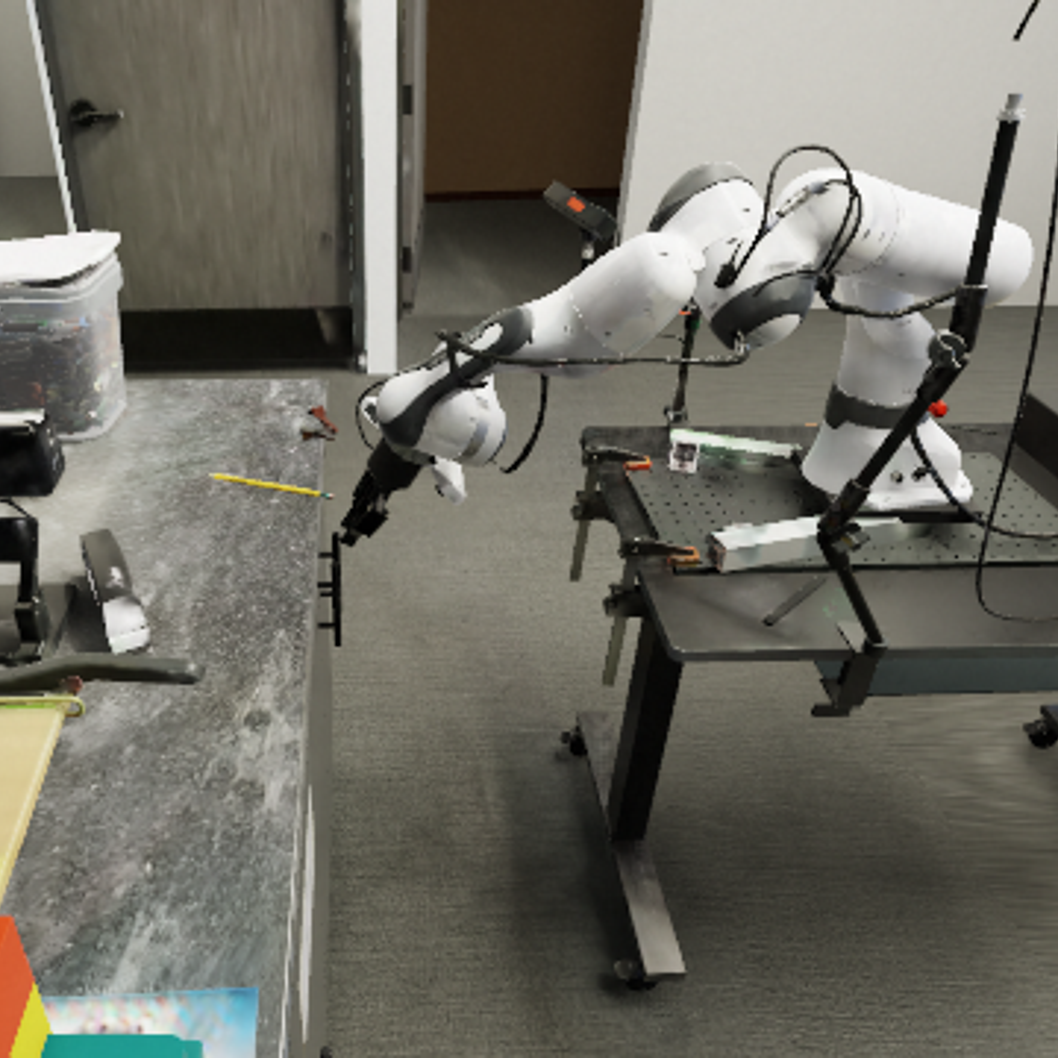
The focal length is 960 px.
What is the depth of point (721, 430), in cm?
166.5
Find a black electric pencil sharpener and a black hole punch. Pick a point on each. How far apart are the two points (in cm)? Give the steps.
Black electric pencil sharpener: at (19, 459), depth: about 127.7 cm
Black hole punch: at (33, 633), depth: about 101.2 cm
Offset in the image plane: about 23.4 cm
Depth offset = 127.7 - 101.2 = 26.5 cm
Distance = sqrt(offset in the image plane^2 + depth offset^2) = sqrt(23.4^2 + 26.5^2) = 35.4 cm
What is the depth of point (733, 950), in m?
1.696
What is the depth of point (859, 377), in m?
1.286
